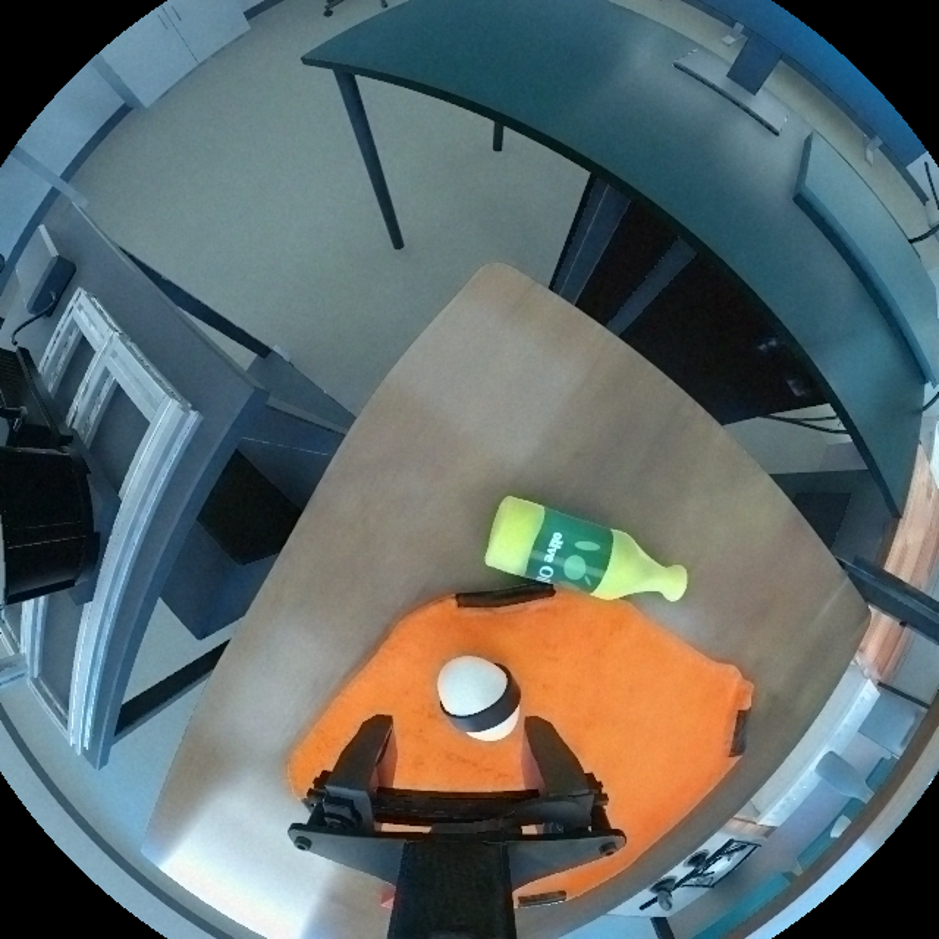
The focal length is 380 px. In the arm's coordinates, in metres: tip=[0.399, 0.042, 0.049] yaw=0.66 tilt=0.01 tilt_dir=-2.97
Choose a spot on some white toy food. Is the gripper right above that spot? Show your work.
White toy food: pixel (492, 716)
Where the gripper would land: (462, 714)
Error right in the image ≈ 0.014 m
Error up in the image ≈ 0.000 m
Image right, in the arm's axes = (cos(yaw), sin(yaw)) = (cos(0.66), sin(0.66)) = (0.790, 0.613)
Image up, in the arm's axes = (-sin(yaw), cos(yaw)) = (-0.613, 0.790)
Move = error right · image right + error up · image up = 0.014 · (0.790, 0.613) + 0.000 · (-0.613, 0.790) = (0.011, 0.009) m
New position = tip + move = (0.399, 0.042) + (0.011, 0.009) = (0.410, 0.051) m
Distance to move = √(0.011² + 0.009²) = 0.014 m
Lined up (within 0.02 m)? 0.014 < 0.02, so yes
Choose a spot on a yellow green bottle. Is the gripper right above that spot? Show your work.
Yellow green bottle: pixel (602, 558)
Where the gripper would land: (462, 714)
Error right in the image ≈ 0.063 m
Error up in the image ≈ 0.074 m
Image right, in the arm's axes = (cos(yaw), sin(yaw)) = (cos(0.66), sin(0.66)) = (0.790, 0.613)
Image up, in the arm's axes = (-sin(yaw), cos(yaw)) = (-0.613, 0.790)
Move = error right · image right + error up · image up = 0.063 · (0.790, 0.613) + 0.074 · (-0.613, 0.790) = (0.004, 0.097) m
New position = tip + move = (0.399, 0.042) + (0.004, 0.097) = (0.403, 0.139) m
Distance to move = √(0.004² + 0.097²) = 0.097 m
Lined up (within 0.02 m)? 0.097 ≥ 0.02, so no
